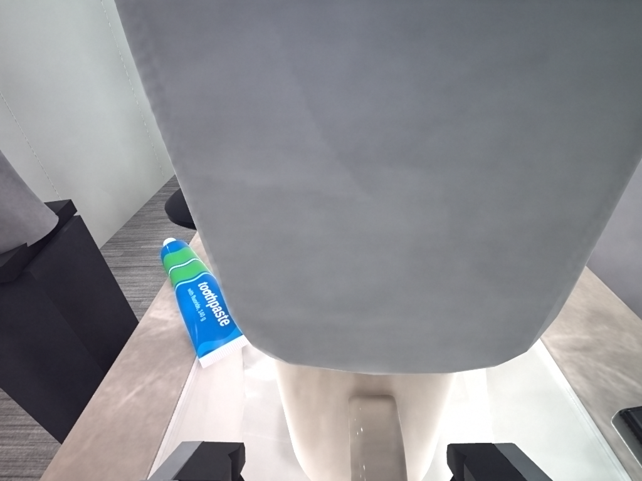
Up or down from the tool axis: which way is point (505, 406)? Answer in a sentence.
It's down.
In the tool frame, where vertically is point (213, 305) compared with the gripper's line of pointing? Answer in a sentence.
Point (213, 305) is 1.2 centimetres up.
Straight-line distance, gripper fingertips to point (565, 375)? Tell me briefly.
Something like 27.5 centimetres.
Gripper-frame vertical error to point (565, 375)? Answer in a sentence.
It's 3.8 centimetres down.
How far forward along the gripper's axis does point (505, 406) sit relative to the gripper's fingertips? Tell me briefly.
Something like 26.6 centimetres.
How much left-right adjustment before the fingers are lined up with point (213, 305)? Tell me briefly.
Probably 12.4 centimetres left.
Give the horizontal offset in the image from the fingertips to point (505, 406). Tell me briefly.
Maybe 17.0 centimetres right.
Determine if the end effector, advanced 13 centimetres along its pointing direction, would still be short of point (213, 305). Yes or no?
Yes
